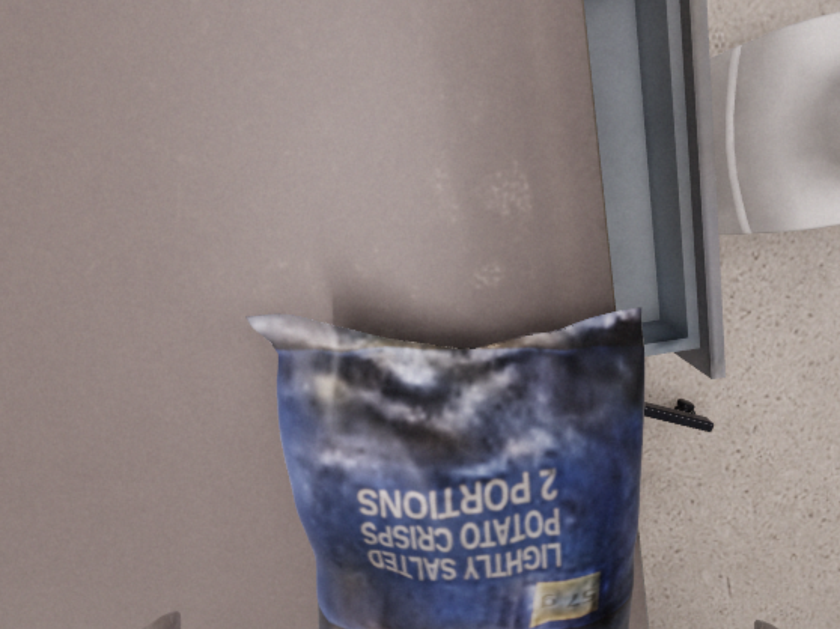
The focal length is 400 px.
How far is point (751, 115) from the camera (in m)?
0.74
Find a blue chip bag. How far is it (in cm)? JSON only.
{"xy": [444, 471], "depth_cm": 12.2}
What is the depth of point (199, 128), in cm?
14.6
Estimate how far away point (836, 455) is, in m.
1.14
